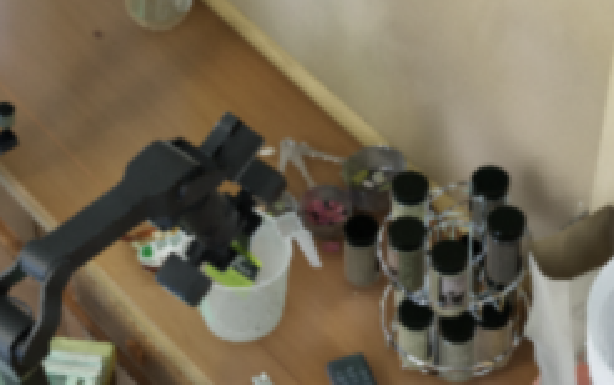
Q: Distance of the spot at 295,178 from camera < 20 feet?
A: yep
Q: Estimate the distance between the camera and the spot at 383,211.
A: approximately 9.3 feet
Q: Let me know the depth of the spot at 582,103.
A: approximately 8.1 feet
Q: how far away is the spot at 53,26 from the spot at 295,178
A: approximately 1.5 feet
Q: The spot at 368,108 is how far from the camera?
A: approximately 9.4 feet
Q: Measure the spot at 600,93 to the spot at 368,108, straight line.
A: approximately 1.6 feet
Q: Compute the depth of the spot at 53,26 in camera coordinates.
A: approximately 10.1 feet
